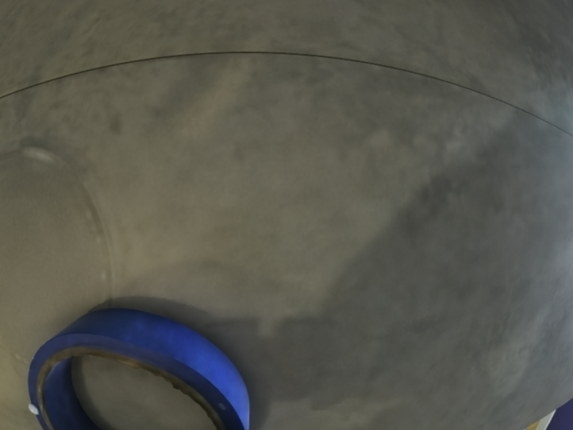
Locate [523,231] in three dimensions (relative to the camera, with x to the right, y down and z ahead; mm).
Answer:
(125, 4, 118)

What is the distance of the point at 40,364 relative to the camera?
0.225 ft

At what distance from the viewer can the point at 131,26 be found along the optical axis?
90 mm

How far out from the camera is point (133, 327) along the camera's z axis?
0.083m

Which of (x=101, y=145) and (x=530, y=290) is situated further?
(x=530, y=290)

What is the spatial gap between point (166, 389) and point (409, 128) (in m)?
0.146

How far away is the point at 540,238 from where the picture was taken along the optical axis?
0.397ft

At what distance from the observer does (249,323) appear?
10.2cm

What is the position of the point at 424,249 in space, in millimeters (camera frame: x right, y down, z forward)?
(56, 13, 110)

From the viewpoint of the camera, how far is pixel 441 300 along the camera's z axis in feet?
0.369

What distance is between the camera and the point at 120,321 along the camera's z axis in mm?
84

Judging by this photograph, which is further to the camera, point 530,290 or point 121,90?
point 530,290

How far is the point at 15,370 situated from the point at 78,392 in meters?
0.044

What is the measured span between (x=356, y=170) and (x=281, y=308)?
2.26 inches

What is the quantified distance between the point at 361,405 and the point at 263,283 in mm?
76

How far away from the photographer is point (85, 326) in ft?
0.249
